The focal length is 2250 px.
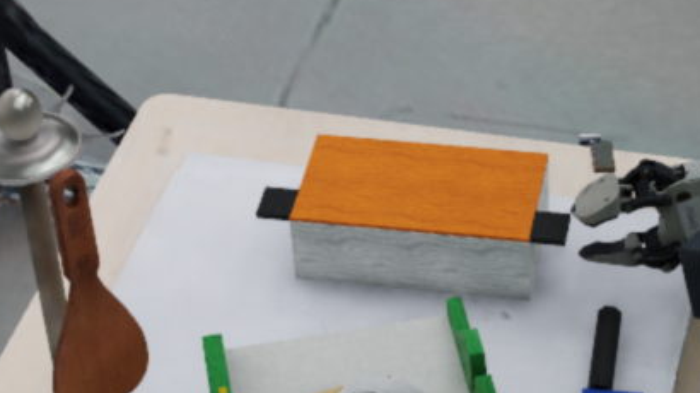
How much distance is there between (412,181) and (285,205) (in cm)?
11.3

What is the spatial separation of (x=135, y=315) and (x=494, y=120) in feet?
4.237

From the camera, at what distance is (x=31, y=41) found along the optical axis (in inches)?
117.02

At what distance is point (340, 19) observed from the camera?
3.392 metres

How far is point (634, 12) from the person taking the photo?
3362 mm

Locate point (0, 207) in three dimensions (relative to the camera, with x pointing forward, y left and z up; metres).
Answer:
(3.102, 0.480, -0.015)

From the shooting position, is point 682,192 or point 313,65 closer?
point 682,192

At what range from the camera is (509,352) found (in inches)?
75.14

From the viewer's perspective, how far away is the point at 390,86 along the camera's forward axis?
3259mm

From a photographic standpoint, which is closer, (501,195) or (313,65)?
(501,195)

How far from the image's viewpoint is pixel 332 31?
3.370m

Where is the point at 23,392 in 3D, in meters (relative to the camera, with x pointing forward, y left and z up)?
(1.939, 0.281, -0.168)

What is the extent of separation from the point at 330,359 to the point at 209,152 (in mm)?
425

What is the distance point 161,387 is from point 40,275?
323 millimetres

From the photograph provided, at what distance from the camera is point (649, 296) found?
76.81 inches

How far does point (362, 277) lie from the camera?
1977 mm

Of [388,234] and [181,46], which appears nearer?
[388,234]
